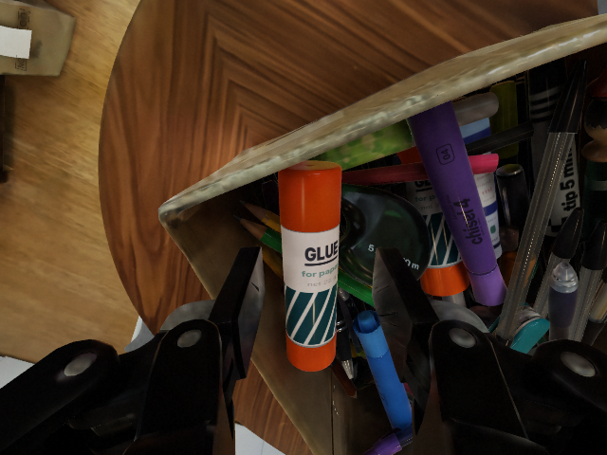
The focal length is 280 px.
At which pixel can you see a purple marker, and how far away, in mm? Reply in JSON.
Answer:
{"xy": [442, 163], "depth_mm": 121}

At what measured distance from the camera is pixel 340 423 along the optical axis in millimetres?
218

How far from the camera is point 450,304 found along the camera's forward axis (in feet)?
0.243

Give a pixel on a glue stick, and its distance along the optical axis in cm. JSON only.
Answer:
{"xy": [308, 285], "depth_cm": 12.6}

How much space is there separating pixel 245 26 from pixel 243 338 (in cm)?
17.6

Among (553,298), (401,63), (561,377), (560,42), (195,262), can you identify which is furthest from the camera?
(401,63)

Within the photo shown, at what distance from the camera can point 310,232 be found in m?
0.117

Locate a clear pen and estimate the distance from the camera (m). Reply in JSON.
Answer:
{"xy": [513, 306], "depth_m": 0.146}

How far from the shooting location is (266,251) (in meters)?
0.164

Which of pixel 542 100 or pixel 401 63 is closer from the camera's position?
pixel 542 100

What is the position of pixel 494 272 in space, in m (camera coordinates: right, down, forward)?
(0.100, 0.024, 0.147)

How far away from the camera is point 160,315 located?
27.6 cm

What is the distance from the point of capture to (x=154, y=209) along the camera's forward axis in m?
0.227

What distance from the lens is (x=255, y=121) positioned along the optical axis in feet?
0.625

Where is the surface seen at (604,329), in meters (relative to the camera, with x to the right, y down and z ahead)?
(0.197, 0.067, 0.181)

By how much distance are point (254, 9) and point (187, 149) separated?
0.097 m

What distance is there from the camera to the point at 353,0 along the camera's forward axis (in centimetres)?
15.7

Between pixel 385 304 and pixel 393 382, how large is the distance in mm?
130

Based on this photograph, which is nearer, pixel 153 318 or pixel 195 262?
pixel 195 262

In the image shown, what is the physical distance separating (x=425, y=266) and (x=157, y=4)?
0.697ft
